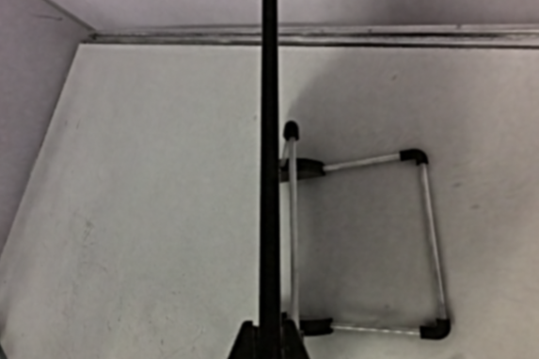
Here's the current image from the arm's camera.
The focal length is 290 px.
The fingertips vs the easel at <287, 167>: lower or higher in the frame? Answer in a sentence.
The fingertips are lower in the frame.
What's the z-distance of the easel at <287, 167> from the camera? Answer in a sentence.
From the lens, the easel at <287, 167> is about 29.7 centimetres away.
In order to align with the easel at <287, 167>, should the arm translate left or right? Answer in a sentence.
Relative to my fingers, the easel at <287, 167> is on my right.
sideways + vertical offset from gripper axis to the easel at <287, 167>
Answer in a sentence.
To center the easel at <287, 167> on the tool axis, the gripper moves 1.8 centimetres to the right and 3.1 centimetres down.
